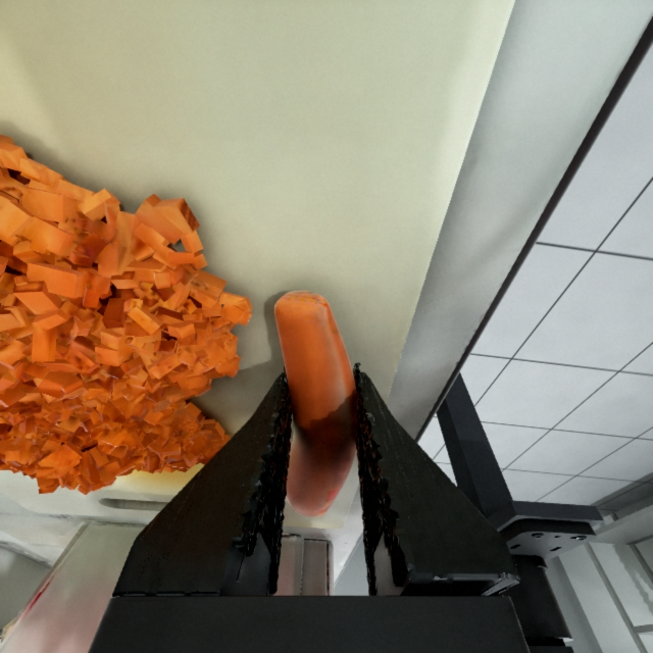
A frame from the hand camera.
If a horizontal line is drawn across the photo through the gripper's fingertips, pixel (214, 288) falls above it.
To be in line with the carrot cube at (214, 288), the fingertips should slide 1.6 inches left.
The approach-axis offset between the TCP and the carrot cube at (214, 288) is 0.3 inches.
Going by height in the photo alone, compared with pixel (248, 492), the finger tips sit higher.
